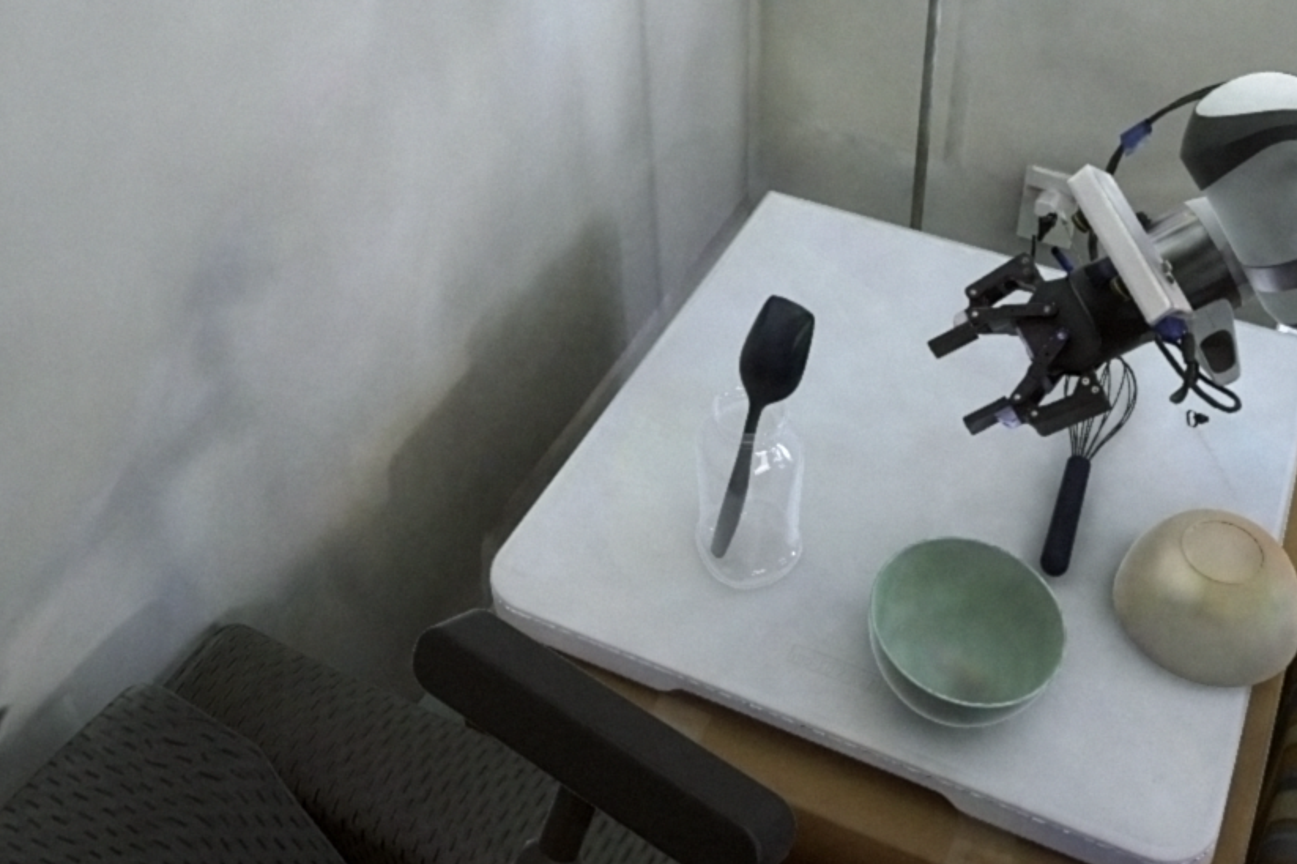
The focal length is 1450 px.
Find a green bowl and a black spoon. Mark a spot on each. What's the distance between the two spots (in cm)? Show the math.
Green bowl: at (944, 625), depth ≈ 115.7 cm
Black spoon: at (780, 319), depth ≈ 110.4 cm
Difference across the image ≈ 27.9 cm
Depth difference = 115.7 − 110.4 = 5.3 cm
Straight-line distance = √(difference across the image² + depth difference²) = √(27.9² + 5.3²) = 28.4 cm
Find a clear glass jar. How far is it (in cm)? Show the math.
Pixel: (766, 511)
Edge pixels: (698, 484), (802, 484)
Size in pixels = 802 − 698 = 104 px
Actual size ≈ 8.2 cm
Depth = focal length × actual size ÷ size in pixels = 1450 × 8.2 ÷ 104 = 114.3 cm
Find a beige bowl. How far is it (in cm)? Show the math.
Pixel: (1242, 592)
Edge pixels: (1175, 674), (1252, 520)
Size in pixels = √((1252 − 1175)² + (674 − 520)²) = 172 px
Actual size ≈ 13.8 cm
Depth = focal length × actual size ÷ size in pixels = 1450 × 13.8 ÷ 172 = 116.3 cm
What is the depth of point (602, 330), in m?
1.830
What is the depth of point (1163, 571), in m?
1.131
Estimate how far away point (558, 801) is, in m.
0.589
